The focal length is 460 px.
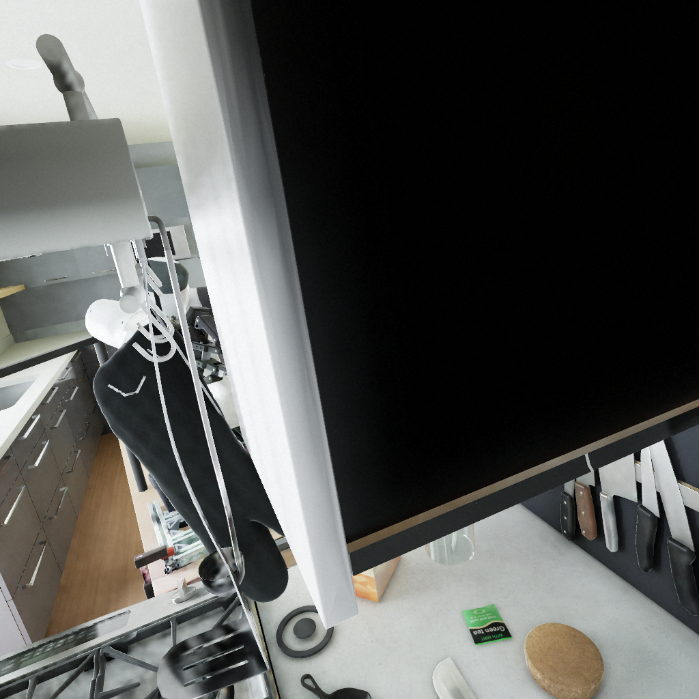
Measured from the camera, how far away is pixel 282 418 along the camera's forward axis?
253 mm

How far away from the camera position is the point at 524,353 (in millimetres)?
318

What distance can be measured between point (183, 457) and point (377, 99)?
445 mm

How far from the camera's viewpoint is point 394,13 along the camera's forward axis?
0.234 m

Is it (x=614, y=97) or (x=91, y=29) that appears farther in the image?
(x=91, y=29)

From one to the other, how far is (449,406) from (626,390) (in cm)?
17.1

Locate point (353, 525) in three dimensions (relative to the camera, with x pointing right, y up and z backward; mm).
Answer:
(3, -113, -295)

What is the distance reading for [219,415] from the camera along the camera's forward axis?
0.528m

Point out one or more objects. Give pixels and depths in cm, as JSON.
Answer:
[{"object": "cleaver", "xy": [618, 470], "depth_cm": 82.0}, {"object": "slicing knife", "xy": [686, 548], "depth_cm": 72.9}, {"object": "green packet", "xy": [481, 628], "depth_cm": 82.7}, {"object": "hanging ladle", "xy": [234, 551], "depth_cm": 45.7}, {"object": "slotted turner", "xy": [175, 683], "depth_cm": 37.7}, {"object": "thick brown disc", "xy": [562, 659], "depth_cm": 72.7}]

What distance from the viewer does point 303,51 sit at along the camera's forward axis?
0.726 feet

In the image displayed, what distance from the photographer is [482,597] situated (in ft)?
2.939

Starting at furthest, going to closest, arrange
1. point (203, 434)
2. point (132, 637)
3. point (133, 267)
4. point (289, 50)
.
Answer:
1. point (132, 637)
2. point (203, 434)
3. point (133, 267)
4. point (289, 50)

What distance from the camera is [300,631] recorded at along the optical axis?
2.845ft

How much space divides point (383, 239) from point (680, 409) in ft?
1.059

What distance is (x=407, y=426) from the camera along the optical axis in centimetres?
29.4

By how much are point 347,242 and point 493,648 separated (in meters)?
0.832

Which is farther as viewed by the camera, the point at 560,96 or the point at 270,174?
the point at 560,96

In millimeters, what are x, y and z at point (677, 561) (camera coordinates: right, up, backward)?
(536, -346, -746)
